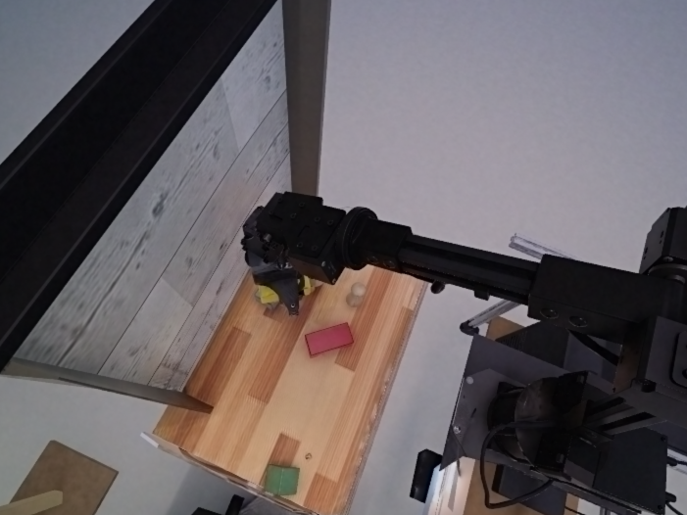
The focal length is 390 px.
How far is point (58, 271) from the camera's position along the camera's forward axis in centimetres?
18.5

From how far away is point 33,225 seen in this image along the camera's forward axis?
0.604 feet

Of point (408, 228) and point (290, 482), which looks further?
point (290, 482)

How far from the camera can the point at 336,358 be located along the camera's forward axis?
538 mm

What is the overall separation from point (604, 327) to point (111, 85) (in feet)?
0.912

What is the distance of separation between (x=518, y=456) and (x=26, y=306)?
501mm

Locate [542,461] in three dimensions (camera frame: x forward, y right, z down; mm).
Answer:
(395, 201, 207)

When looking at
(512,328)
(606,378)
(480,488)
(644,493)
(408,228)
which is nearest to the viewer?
(408,228)

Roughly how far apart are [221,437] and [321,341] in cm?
17.2

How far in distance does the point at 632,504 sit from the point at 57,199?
0.609 m

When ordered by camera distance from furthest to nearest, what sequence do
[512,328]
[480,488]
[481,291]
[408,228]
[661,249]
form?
[512,328] > [480,488] > [408,228] > [481,291] > [661,249]

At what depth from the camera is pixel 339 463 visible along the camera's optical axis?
0.490m

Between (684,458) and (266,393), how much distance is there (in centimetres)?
58.7

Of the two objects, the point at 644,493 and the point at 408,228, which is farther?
the point at 644,493

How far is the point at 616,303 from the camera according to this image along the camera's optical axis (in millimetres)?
192

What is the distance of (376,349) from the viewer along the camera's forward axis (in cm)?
54.8

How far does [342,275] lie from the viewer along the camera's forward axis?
585 mm

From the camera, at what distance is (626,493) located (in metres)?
0.436

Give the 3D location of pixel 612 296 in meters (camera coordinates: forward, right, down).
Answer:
(0.195, 0.133, 0.019)

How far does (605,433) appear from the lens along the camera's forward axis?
0.337m

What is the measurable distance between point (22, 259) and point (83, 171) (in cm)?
5.2

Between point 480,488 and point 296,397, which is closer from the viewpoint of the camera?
point 296,397

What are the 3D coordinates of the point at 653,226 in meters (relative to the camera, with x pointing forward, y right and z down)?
(0.216, 0.169, -0.017)
